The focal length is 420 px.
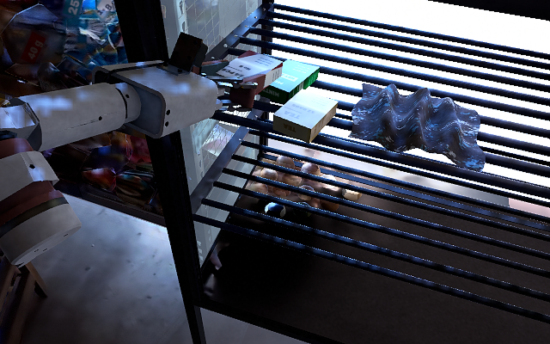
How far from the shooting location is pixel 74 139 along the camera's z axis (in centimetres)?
32.1

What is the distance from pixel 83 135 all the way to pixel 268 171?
0.839 m

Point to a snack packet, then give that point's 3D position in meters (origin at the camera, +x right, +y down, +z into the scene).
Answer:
(106,156), at (-0.468, -0.042, 1.174)

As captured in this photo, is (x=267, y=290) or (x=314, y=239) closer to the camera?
(x=267, y=290)

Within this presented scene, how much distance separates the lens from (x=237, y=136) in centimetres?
96.7

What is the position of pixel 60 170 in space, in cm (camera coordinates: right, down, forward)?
(-60.7, -0.4, 120.0)

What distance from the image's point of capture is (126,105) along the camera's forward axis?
1.171 ft

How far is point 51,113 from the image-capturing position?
0.295 metres

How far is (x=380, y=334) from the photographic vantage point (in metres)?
0.892

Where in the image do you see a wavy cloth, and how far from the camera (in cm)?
(427, 119), 58.6 cm

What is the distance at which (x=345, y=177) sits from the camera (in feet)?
3.938

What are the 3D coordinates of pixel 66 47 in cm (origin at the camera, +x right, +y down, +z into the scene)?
(-45.0, -26.8, 91.6)

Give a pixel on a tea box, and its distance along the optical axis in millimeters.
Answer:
(309, 122), 536 millimeters

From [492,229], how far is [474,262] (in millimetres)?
130

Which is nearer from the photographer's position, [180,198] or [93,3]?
[180,198]

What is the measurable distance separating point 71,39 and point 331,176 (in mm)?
704

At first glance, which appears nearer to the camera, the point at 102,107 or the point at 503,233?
the point at 102,107

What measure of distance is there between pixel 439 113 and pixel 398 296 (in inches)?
20.16

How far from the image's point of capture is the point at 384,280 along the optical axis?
3.215 feet

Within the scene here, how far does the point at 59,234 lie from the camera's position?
0.259 meters
